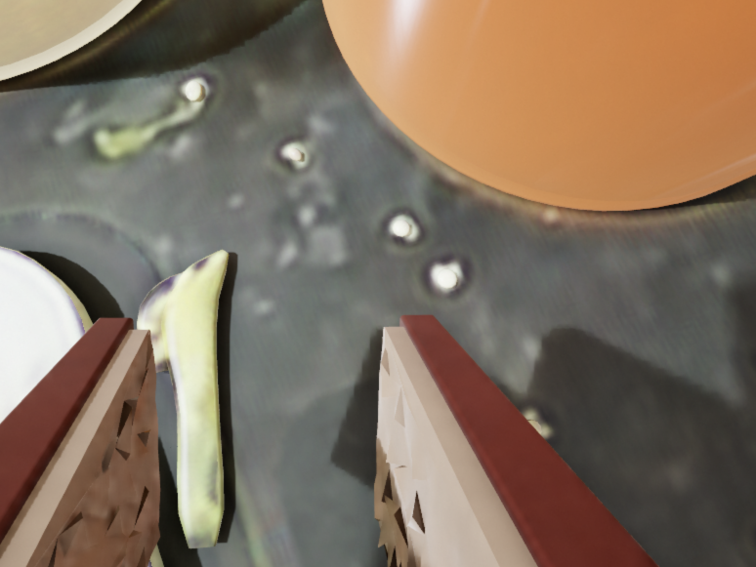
forward gripper travel left to the green vegetable scrap at pixel (189, 328) - 0.042 m.
gripper line-up move for pixel (392, 173) - Right by 0.024 m, then up by 0.019 m.
lateral correction for the green vegetable scrap at pixel (189, 328) - Left.
